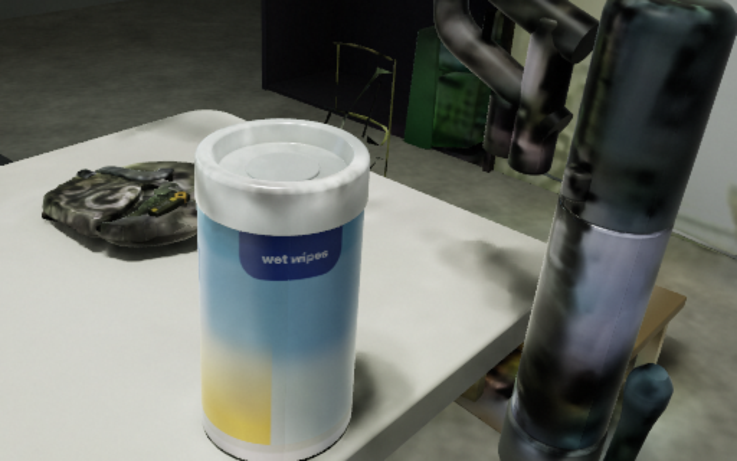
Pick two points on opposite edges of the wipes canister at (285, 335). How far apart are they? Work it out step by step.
Actual span ≈ 10.3 cm
Endpoints: (200, 333), (356, 337)
Apparent span = √((356 - 200)² + (337 - 333)²) = 156 px
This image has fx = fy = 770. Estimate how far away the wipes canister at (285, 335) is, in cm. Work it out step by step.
Depth = focal length · actual span / apparent span = 770 · 10.3 / 156 = 50.8 cm
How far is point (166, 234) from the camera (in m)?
0.74
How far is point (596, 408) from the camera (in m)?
0.60
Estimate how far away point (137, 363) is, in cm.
61.2
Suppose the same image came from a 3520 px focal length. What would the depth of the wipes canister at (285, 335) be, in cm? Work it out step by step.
Depth = focal length · actual span / apparent span = 3520 · 10.3 / 156 = 232.4 cm
